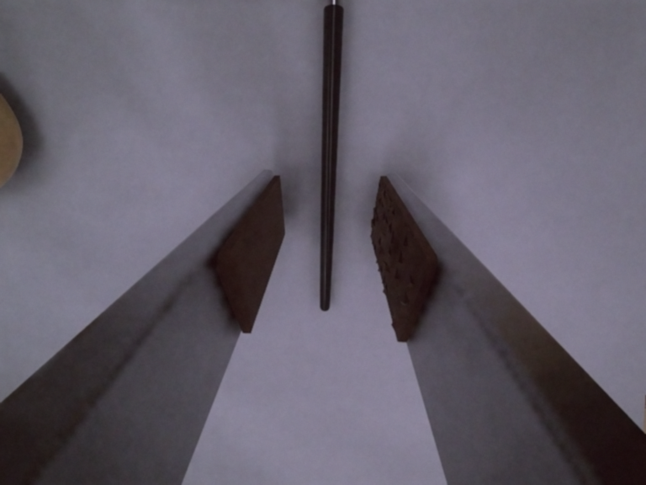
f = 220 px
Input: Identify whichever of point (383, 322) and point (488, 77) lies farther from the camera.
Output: point (383, 322)
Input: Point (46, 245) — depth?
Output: 10.8 cm
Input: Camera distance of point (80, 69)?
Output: 7.5 cm
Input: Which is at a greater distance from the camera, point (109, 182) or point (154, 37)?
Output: point (109, 182)
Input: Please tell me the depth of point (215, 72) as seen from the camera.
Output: 7.4 cm
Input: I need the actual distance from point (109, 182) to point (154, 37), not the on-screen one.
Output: 5.7 cm
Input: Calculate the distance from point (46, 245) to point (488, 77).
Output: 19.8 cm
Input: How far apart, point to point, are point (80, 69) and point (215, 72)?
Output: 4.6 cm
